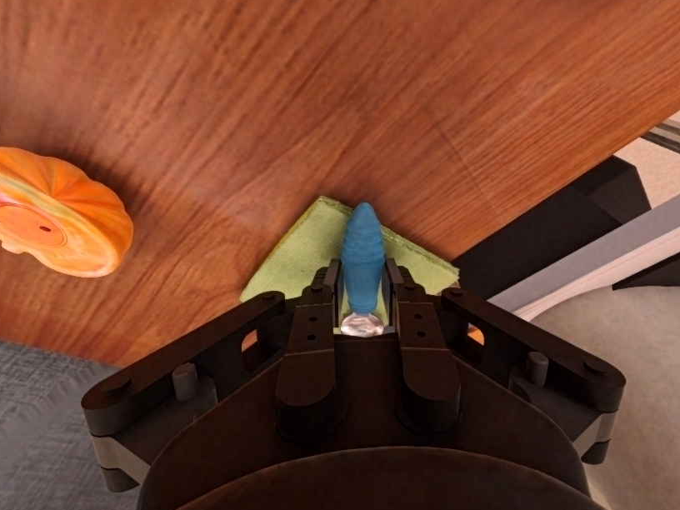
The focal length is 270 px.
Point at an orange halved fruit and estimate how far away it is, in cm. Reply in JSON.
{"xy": [71, 240], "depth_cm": 11.1}
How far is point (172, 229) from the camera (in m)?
0.15
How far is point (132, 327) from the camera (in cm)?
20.1
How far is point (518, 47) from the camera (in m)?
0.11
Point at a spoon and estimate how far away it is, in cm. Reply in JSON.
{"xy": [365, 255], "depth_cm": 13.9}
